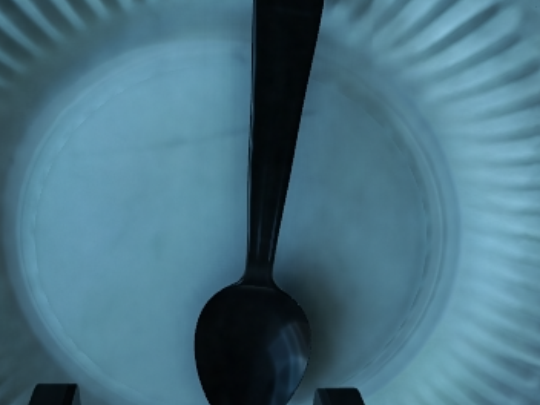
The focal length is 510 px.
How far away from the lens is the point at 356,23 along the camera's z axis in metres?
0.143

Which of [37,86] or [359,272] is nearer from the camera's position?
[37,86]

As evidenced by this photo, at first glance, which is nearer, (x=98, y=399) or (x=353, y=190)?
(x=353, y=190)

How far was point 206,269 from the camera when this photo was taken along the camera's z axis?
17.1cm

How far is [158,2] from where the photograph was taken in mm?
133

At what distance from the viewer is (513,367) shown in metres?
0.179

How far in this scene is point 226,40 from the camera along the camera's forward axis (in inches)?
5.72

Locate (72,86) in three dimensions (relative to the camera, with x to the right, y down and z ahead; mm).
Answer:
(-59, -35, 145)

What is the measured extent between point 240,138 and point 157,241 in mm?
44

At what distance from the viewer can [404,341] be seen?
0.190m

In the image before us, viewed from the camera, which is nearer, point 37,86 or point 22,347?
point 37,86

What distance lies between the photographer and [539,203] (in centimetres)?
15.6

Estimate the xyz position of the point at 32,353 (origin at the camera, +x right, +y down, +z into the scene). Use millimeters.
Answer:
(-86, 55, 178)

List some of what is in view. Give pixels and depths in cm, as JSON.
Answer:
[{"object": "black spoon", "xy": [264, 336], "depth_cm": 18.1}]

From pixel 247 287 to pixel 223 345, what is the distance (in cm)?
2.9

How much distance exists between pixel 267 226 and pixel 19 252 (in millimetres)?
87

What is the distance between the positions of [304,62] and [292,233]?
6.0 centimetres

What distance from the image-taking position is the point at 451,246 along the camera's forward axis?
178 mm
